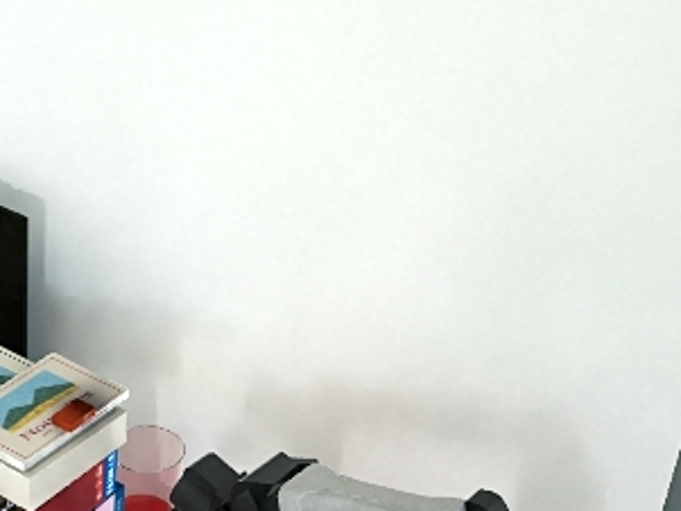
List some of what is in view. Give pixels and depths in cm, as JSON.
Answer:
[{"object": "paperback", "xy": [14, 426], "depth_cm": 164.2}]

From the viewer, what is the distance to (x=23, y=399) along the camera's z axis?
1.68 metres

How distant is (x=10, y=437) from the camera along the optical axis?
1624mm

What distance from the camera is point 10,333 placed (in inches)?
76.56

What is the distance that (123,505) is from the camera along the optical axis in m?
1.85

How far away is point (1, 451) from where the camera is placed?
160.3 centimetres

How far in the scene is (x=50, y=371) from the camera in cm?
173.3
